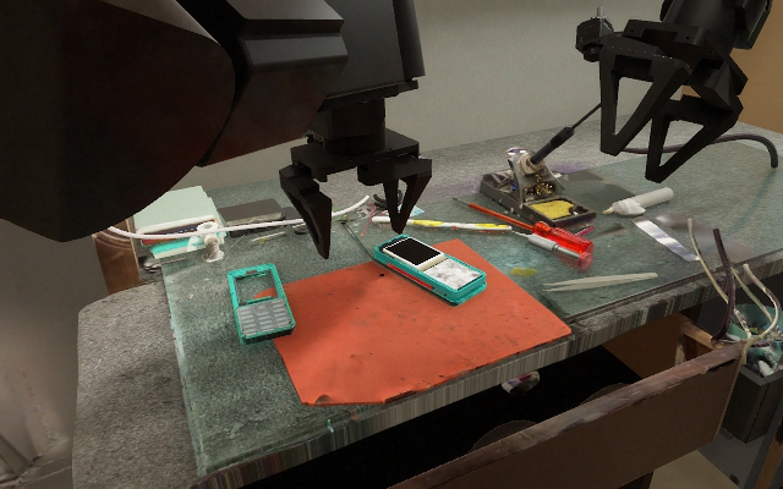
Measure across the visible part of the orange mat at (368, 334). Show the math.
Real size ≈ 24.8 cm
Opposite edges: (281, 358), (527, 292)
Size in pixels = √((527 - 281)² + (358 - 292)²) = 255 px
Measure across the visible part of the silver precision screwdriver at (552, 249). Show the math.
Real size ≈ 7.8 cm
Opposite edges: (527, 240), (591, 263)
Size in pixels = √((591 - 527)² + (263 - 240)²) = 68 px
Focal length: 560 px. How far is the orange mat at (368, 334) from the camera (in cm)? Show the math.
Depth = focal length · real size / size in pixels = 560 · 24.8 / 255 = 54.5 cm
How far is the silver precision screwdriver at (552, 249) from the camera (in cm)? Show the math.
Depth = focal length · real size / size in pixels = 560 · 7.8 / 68 = 64.2 cm
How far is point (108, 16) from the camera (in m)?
0.153
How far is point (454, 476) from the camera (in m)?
0.431
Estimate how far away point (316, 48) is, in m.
0.270
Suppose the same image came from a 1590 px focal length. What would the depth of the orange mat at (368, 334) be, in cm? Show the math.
Depth = focal length · real size / size in pixels = 1590 · 24.8 / 255 = 154.6 cm
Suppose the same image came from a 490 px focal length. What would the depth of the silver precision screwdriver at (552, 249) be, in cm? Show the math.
Depth = focal length · real size / size in pixels = 490 · 7.8 / 68 = 56.2 cm
